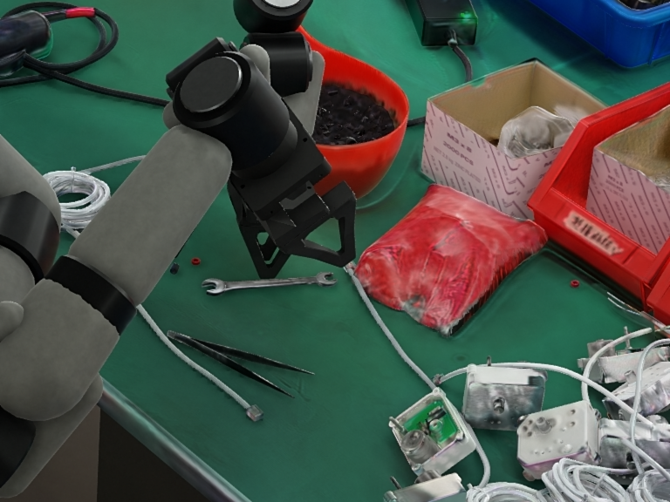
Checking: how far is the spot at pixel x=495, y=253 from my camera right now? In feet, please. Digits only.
7.9
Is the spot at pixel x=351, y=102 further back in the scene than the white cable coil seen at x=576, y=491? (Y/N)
Y.
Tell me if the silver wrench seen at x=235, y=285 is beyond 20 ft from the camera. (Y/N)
N.
